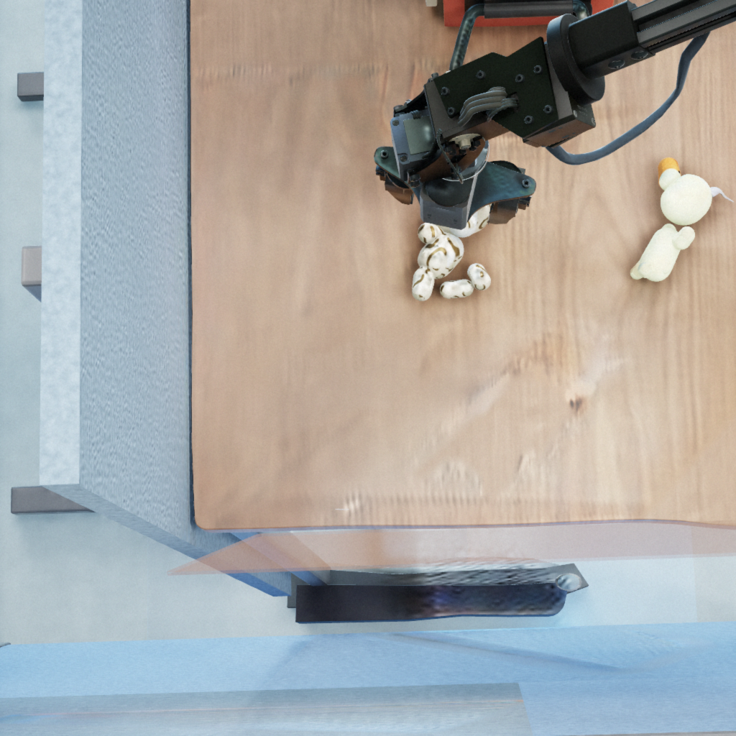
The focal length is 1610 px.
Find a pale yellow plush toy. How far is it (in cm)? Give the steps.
Location: (692, 190)
Opposite edges: (670, 221), (699, 176)
Size in the image = √((699 - 670)² + (221 - 176)²) = 54 px
True size ≈ 3.5 cm
Depth = focal length × true size / size in the image = 1610 × 3.5 / 54 = 104.4 cm
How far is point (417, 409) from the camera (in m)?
1.07
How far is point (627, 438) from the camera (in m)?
1.06
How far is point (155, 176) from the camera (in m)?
1.00
